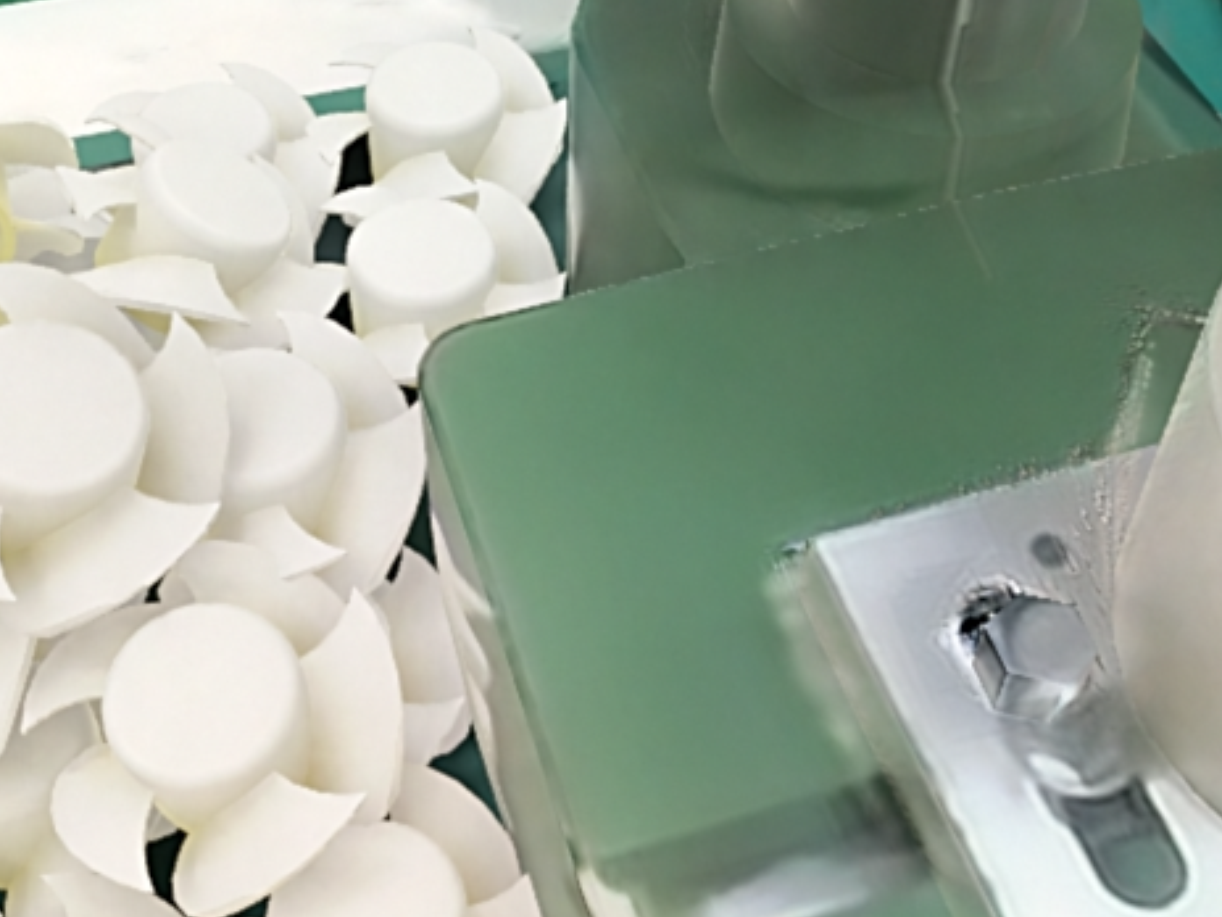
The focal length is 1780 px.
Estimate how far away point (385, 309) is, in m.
0.283
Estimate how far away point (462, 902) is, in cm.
21.8
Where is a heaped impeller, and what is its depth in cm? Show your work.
Location: (256, 725)
Edge pixels: (58, 834), (378, 620)
Size in the image = sqrt((378 - 58)^2 + (834 - 620)^2) = 385 px
Physical size ≈ 4.6 cm
Depth = focal length * physical size / size in the image = 1780 * 4.6 / 385 = 21.3 cm
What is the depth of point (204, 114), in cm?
30.5
